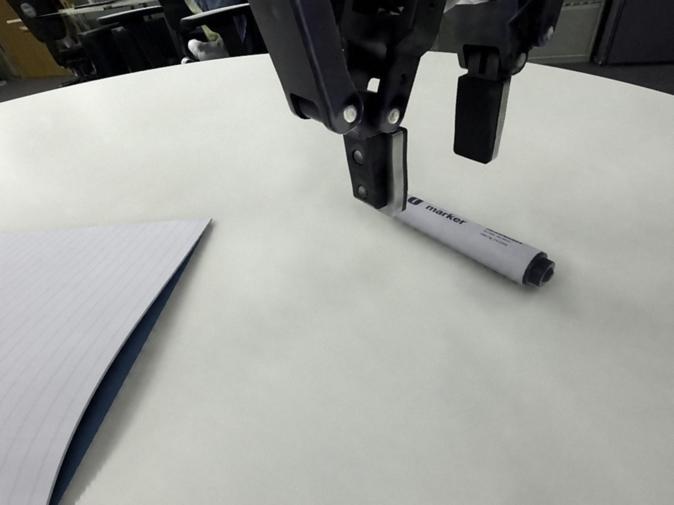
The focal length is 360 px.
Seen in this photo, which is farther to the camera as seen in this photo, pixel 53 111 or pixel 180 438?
pixel 53 111

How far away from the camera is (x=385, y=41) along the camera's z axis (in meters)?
0.112

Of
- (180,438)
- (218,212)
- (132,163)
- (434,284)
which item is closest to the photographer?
(180,438)

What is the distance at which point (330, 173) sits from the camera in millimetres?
284

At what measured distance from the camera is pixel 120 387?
160 mm

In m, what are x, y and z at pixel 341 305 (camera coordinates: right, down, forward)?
(0.002, 0.026, 0.180)

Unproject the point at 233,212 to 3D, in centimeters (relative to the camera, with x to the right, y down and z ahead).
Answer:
(-7.3, -2.9, 26.0)

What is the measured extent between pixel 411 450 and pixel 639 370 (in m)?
0.091

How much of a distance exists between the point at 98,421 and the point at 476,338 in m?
0.160

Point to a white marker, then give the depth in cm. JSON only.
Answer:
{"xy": [485, 244], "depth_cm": 17.6}

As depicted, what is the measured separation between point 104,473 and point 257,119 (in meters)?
0.351

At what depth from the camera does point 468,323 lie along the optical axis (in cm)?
16.2

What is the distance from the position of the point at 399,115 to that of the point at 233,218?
0.531ft

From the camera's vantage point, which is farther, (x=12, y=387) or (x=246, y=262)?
(x=246, y=262)

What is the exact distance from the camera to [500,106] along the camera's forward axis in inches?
6.23

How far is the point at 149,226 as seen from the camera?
0.253 metres

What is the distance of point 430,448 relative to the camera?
4.93 inches

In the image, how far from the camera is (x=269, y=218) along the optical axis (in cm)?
24.7
